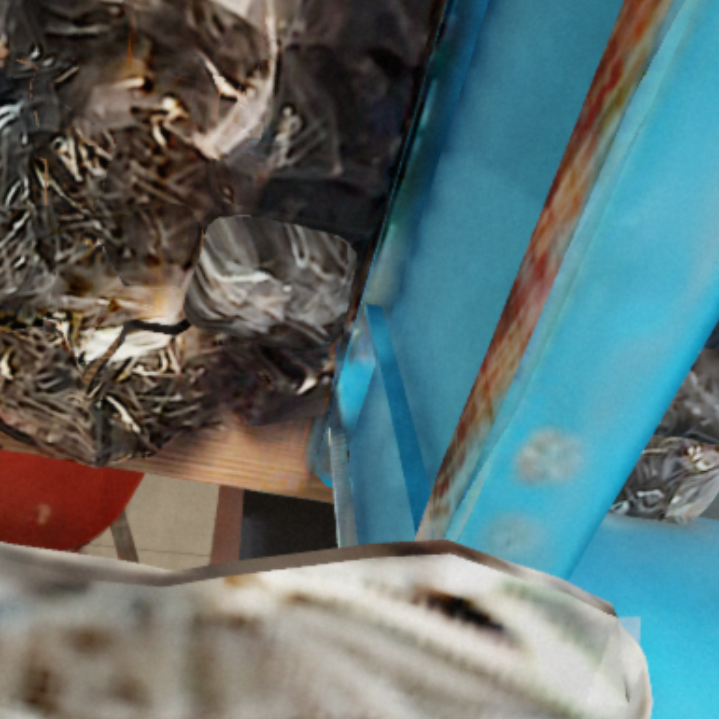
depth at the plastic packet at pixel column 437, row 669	0.06 meters.
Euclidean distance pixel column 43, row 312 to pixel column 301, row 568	0.31 meters.
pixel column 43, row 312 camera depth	0.34 meters.
